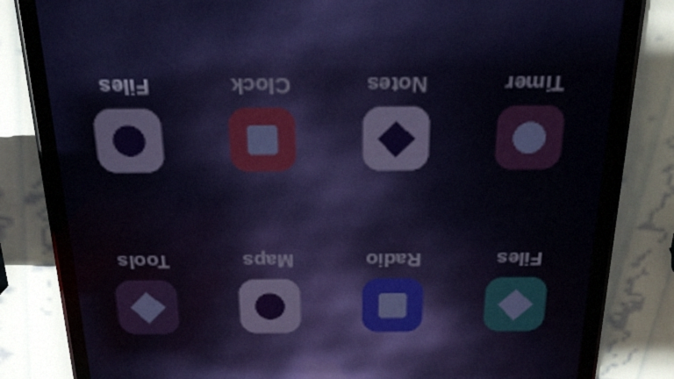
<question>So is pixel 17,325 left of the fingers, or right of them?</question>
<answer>Hmm, left.</answer>
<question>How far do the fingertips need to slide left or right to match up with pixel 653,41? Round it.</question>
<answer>Roughly 4 cm to the right for pixel 653,41.</answer>
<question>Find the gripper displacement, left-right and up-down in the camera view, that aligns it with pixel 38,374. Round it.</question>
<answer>Roughly 5 cm to the left and 3 cm down.</answer>
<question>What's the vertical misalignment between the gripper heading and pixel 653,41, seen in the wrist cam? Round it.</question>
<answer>Nudge it 2 cm up.</answer>
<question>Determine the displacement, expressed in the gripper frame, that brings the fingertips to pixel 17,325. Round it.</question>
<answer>The TCP reaches pixel 17,325 after a tool-frame translation of 5 cm to the left, 2 cm down and 1 cm forward.</answer>
